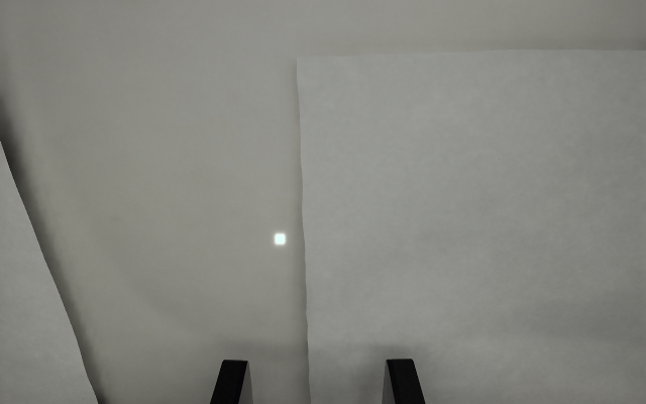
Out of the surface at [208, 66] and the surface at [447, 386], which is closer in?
the surface at [208, 66]
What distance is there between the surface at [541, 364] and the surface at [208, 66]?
13.6 cm
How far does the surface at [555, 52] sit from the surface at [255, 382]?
12.9 cm
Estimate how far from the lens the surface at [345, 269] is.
10.3 cm
